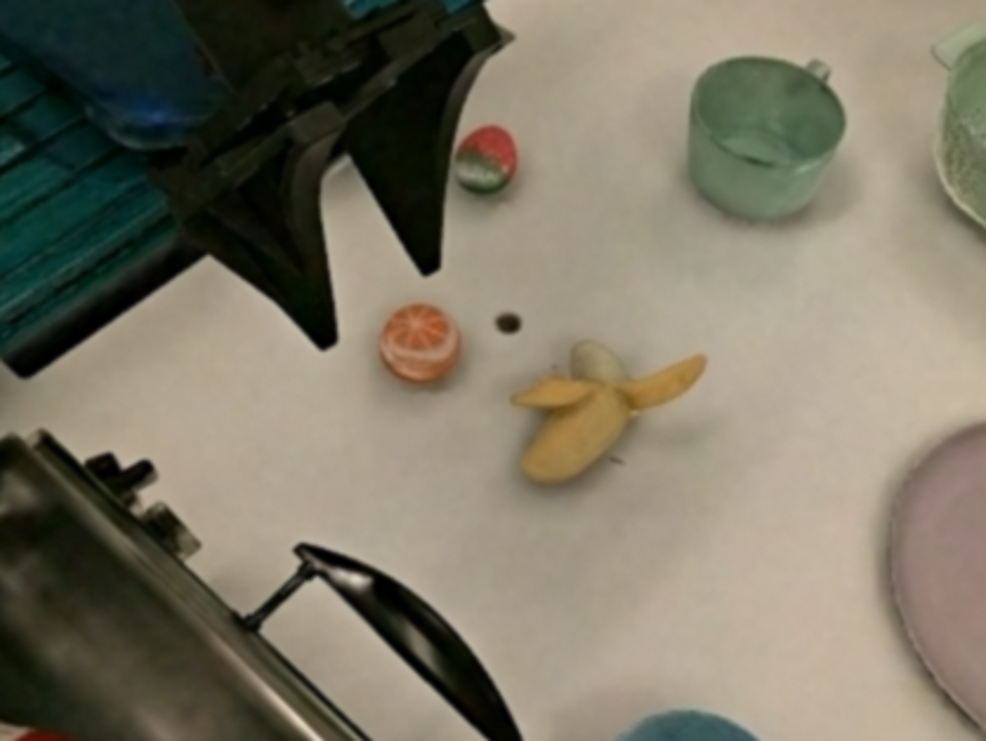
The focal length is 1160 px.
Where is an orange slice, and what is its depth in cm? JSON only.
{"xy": [421, 355], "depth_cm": 79.6}
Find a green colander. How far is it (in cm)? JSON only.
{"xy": [973, 53], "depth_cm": 96.5}
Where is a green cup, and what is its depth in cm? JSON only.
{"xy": [734, 156], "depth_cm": 88.3}
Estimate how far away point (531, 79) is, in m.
1.03
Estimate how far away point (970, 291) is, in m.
0.93
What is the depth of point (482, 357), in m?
0.84
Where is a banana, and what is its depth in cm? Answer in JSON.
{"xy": [609, 392], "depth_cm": 77.7}
